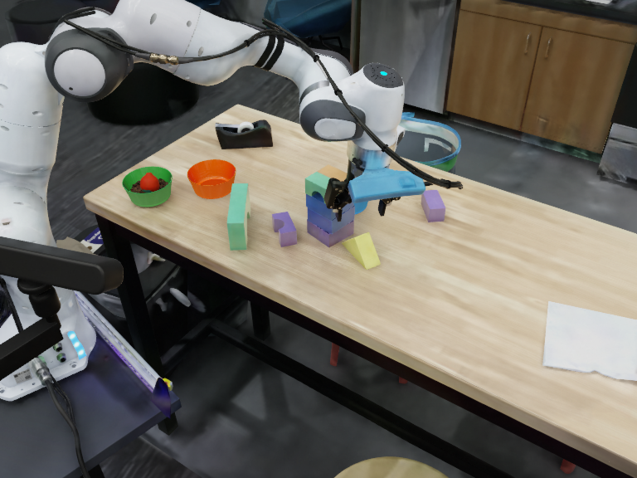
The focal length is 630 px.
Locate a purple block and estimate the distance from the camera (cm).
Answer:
[435, 205], 143.8 cm

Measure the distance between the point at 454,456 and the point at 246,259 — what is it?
856 millimetres

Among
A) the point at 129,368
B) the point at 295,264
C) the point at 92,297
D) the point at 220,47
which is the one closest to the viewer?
the point at 220,47

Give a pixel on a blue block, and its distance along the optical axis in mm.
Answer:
(334, 223), 1347 mm

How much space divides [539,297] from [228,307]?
3.982 ft

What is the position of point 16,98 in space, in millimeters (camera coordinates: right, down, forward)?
(-452, -210, 936)

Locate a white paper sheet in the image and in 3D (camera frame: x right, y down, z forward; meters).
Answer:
(608, 348), at (0.531, 0.200, 1.145)

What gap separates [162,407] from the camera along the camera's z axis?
112.3 cm

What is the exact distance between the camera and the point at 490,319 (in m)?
1.21

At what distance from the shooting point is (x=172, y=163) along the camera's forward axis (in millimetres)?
1664

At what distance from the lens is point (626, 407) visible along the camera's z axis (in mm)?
1047

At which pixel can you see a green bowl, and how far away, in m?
(164, 174), 1.558 m

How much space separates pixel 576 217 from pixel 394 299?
0.52 m

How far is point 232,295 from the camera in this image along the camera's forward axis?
2.23 metres

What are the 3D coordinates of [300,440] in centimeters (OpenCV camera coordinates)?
(-6.1, 68.7, 213.8)

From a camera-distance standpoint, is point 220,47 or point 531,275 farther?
point 531,275

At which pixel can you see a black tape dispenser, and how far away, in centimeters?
[261,133], 169.3 centimeters

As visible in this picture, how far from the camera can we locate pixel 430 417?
7.243ft

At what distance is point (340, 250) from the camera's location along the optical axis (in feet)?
4.52

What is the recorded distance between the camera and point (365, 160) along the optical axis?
1122 mm

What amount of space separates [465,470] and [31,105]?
4.680ft

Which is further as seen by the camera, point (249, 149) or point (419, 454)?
point (419, 454)

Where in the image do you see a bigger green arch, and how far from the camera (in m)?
[238,223], 1.334 m
